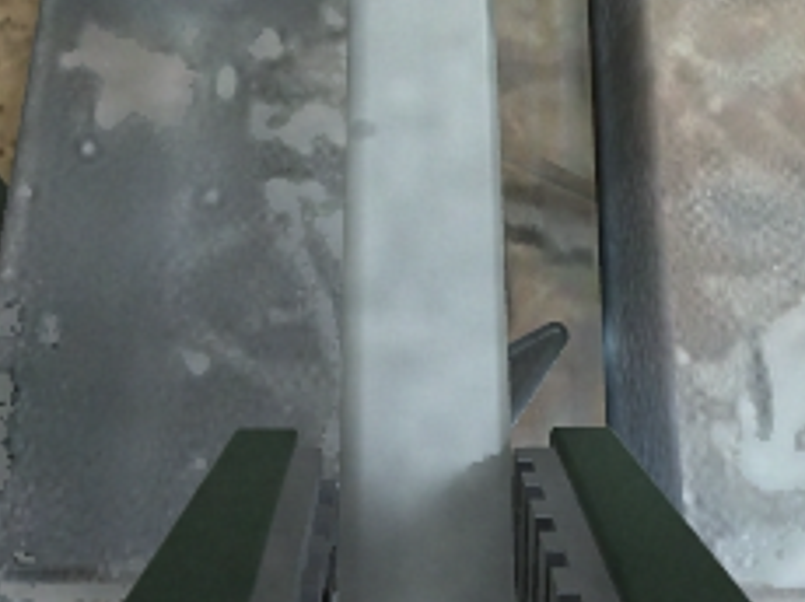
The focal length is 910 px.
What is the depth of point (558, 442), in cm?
6.6
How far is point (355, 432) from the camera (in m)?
0.068
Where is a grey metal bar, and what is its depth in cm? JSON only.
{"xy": [446, 554], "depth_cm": 6.5}
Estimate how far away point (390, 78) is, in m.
0.076
